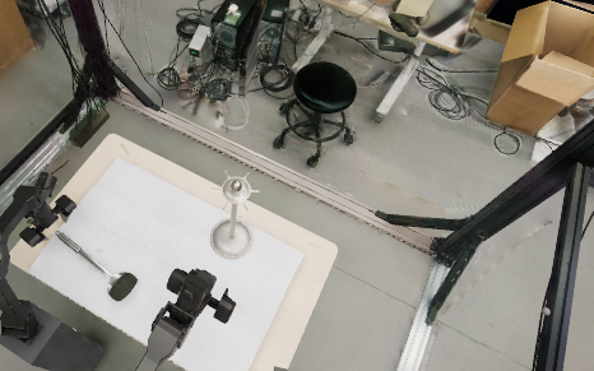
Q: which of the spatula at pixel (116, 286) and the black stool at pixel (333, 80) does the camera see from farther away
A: The black stool.
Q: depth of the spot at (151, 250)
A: 1.52 metres.
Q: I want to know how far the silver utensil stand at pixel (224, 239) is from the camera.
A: 1.56 metres.
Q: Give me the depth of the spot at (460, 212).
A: 2.52 metres.
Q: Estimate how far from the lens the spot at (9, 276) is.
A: 2.02 metres.
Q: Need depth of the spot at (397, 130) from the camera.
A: 2.70 metres.
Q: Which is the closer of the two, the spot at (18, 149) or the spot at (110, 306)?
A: The spot at (110, 306).
